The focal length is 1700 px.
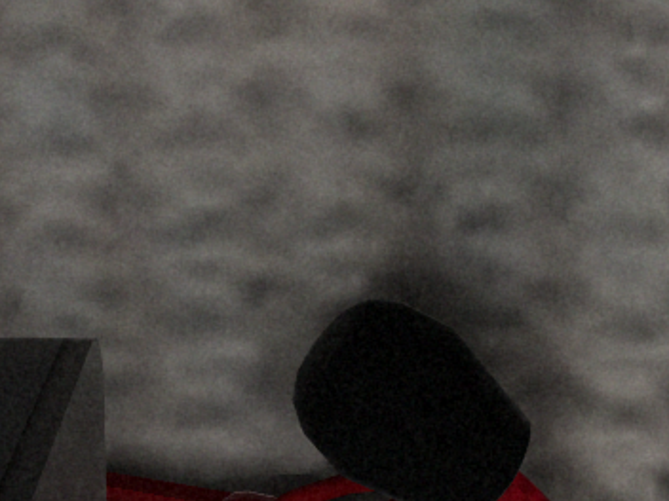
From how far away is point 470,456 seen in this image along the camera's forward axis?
12.6 centimetres

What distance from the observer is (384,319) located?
0.413 feet

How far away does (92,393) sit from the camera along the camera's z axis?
9.0 centimetres

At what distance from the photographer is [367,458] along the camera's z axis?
0.125m

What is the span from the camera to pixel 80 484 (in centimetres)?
8.5

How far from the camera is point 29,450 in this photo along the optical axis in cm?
7.5

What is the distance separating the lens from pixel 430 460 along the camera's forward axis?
0.411ft
